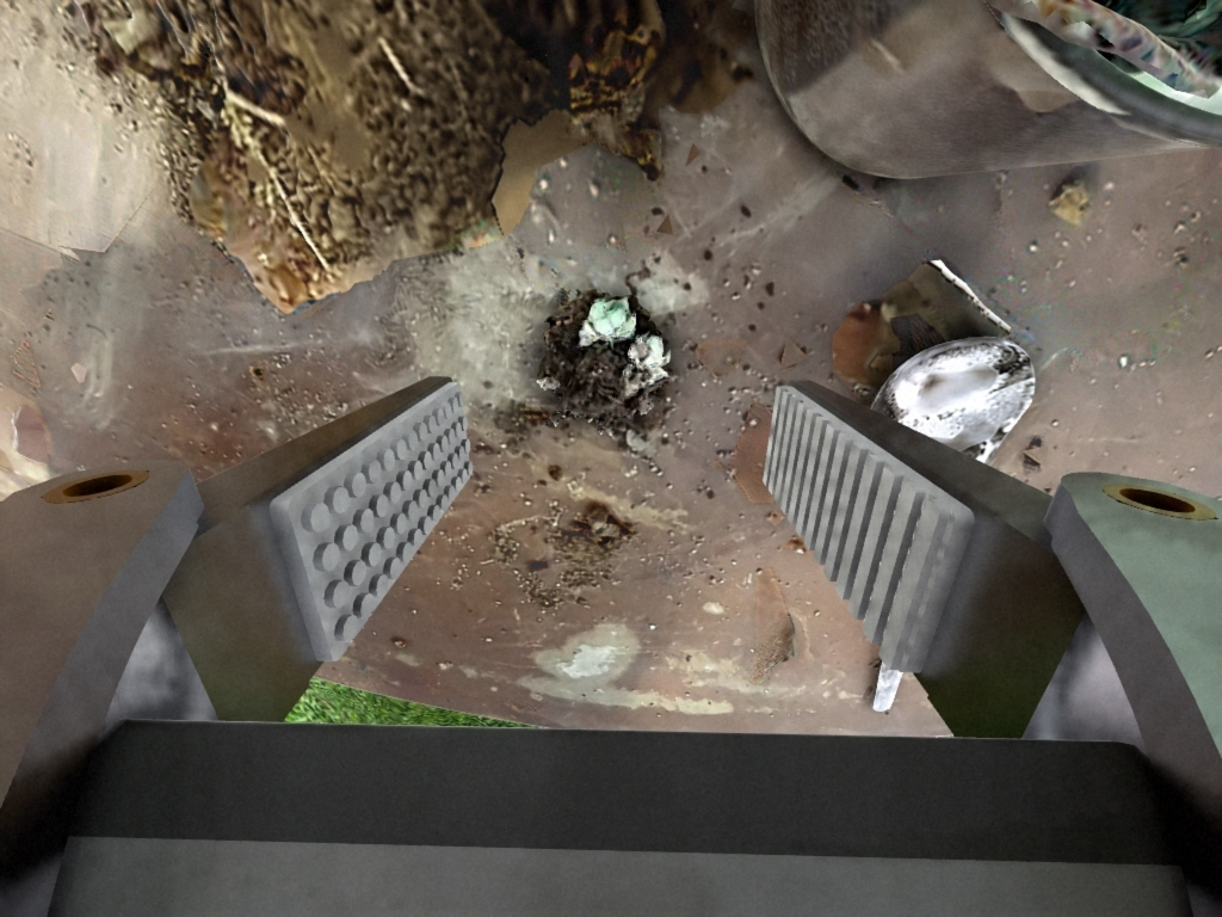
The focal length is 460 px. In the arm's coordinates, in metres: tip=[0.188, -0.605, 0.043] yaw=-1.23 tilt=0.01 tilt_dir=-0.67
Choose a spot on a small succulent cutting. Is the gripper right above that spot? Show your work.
Small succulent cutting: pixel (608, 328)
Spot straight below the gripper: (617, 366)
Gap right in the image ≈ -0.004 m
Gap up in the image ≈ 0.014 m
Image right, in the arm's axes = (cos(yaw), sin(yaw)) = (cos(-1.23), sin(-1.23)) = (0.334, -0.942)
Image up, in the arm's axes = (-sin(yaw), cos(yaw)) = (0.942, 0.334)
Move = gap right · image right + gap up · image up = -0.004 · (0.334, -0.942) + 0.014 · (0.942, 0.334) = (0.012, 0.008) m
Goal = tip + move = (0.188, -0.605) + (0.012, 0.008) = (0.200, -0.597) m
Length of the move = √(0.012² + 0.008²) = 0.014 m
Lined up (within 0.02 m)? 0.014 < 0.02, so yes
